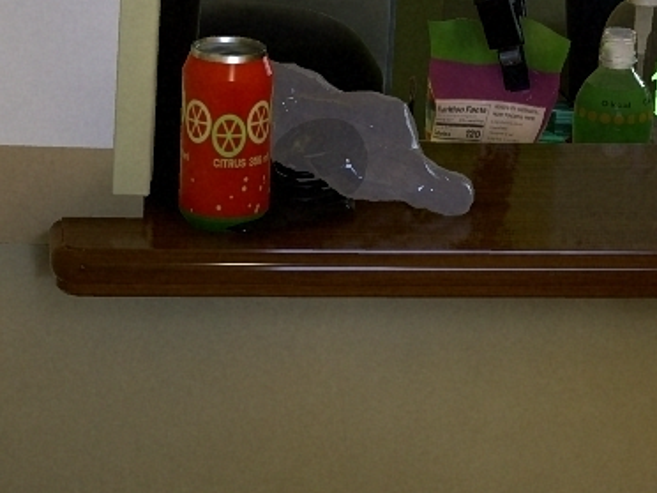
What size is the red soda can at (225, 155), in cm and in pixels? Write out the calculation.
Physical span ≈ 14.4 cm
Opposite edges: (223, 231), (229, 35)
Span in the image = √((229 - 223)² + (231 - 35)²) = 196 px
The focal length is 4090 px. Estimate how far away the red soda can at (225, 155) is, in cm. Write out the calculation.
Distance = focal length · physical span / span in the image = 4090 · 14.4 / 196 = 300.5 cm
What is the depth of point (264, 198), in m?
2.988
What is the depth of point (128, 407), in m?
3.048
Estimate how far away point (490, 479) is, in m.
3.102
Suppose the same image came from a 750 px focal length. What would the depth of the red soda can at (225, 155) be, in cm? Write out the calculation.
Distance = focal length · physical span / span in the image = 750 · 14.4 / 196 = 55.1 cm
